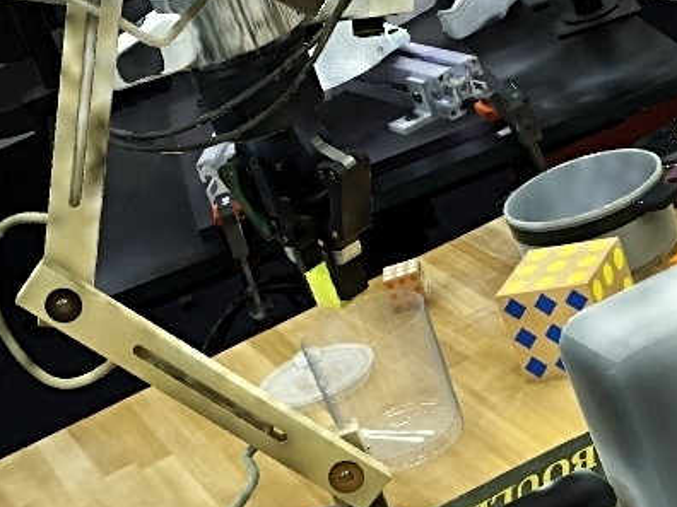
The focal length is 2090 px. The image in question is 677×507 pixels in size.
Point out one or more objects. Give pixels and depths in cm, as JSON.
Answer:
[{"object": "desk lamp", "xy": [101, 326], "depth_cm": 121.5}, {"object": "clear container", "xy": [397, 383], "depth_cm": 136.0}, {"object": "yellow cube", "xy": [322, 277], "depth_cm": 137.1}]

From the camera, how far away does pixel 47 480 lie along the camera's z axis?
5.217ft

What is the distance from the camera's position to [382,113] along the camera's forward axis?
6.437 ft

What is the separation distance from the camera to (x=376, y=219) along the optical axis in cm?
188.1

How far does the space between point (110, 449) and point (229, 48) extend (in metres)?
0.431

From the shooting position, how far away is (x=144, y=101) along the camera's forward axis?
2372 mm

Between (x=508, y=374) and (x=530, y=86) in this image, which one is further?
(x=530, y=86)

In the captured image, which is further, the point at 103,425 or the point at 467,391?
the point at 103,425

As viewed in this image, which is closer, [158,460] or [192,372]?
[192,372]

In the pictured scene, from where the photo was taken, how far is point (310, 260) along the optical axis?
138.6cm

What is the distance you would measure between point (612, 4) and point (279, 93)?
81.2 cm

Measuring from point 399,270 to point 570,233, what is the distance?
17.0 cm

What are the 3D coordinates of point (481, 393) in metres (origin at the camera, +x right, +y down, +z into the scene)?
(0.099, 0.098, 1.456)

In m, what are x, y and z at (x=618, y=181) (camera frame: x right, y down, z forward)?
(0.218, -0.056, 1.631)

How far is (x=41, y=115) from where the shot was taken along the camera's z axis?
2459mm

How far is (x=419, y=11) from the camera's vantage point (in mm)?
2237

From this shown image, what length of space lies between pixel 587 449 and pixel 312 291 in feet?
0.952

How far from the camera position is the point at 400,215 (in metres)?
1.884
